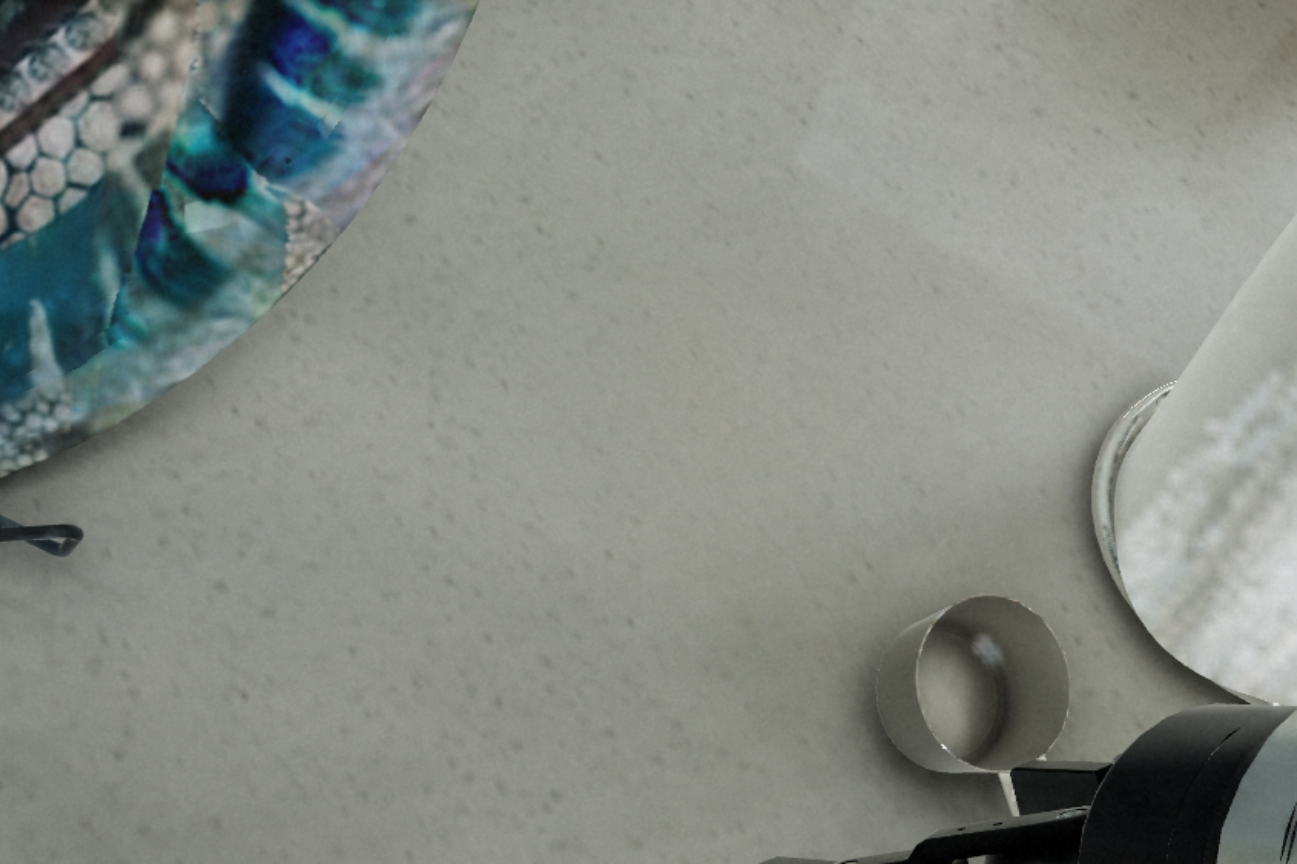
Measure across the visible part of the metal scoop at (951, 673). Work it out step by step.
Physical size: about 5.7 cm
Endpoints: (892, 641), (1060, 732)
Apparent size = sqrt((1060 - 892)^2 + (732 - 641)^2) = 191 px
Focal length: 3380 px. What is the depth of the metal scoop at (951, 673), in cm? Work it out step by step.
Depth = focal length * physical size / apparent size = 3380 * 5.7 / 191 = 100.9 cm
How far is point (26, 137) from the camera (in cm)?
95.4
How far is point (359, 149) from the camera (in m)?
1.003
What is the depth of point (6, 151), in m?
0.952
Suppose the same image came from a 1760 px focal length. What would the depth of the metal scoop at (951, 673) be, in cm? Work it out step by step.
Depth = focal length * physical size / apparent size = 1760 * 5.7 / 191 = 52.5 cm
